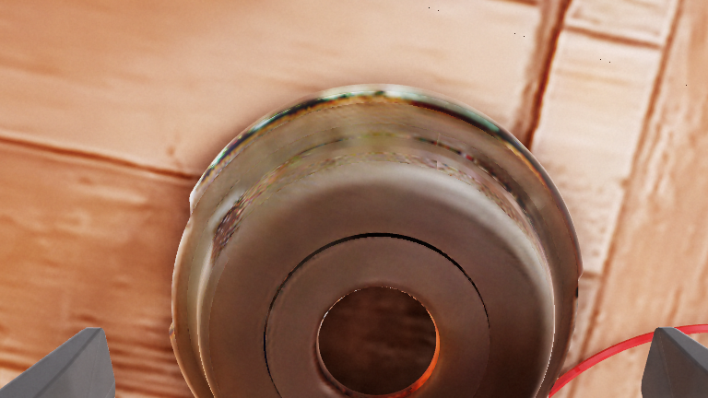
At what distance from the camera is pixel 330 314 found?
18.0cm

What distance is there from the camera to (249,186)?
6.10 inches

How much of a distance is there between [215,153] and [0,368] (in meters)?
0.07

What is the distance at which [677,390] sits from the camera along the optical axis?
0.12 m

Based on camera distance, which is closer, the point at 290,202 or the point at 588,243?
the point at 290,202

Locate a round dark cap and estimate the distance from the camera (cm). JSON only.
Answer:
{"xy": [484, 193], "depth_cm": 14.4}

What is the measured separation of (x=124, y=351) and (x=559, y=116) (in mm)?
107

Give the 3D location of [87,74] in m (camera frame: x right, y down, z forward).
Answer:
(-0.055, -0.026, 0.169)

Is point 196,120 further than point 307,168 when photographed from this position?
Yes

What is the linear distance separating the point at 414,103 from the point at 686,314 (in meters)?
0.08

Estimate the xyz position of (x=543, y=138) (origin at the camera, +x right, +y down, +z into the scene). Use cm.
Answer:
(4.0, -1.3, 17.2)

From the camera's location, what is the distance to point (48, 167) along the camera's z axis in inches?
6.82

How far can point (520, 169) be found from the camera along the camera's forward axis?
15.8cm

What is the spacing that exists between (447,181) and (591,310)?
0.194ft

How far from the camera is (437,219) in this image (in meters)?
0.14

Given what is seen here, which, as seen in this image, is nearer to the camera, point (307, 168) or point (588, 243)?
point (307, 168)

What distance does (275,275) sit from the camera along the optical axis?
0.14m

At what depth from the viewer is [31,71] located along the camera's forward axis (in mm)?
169
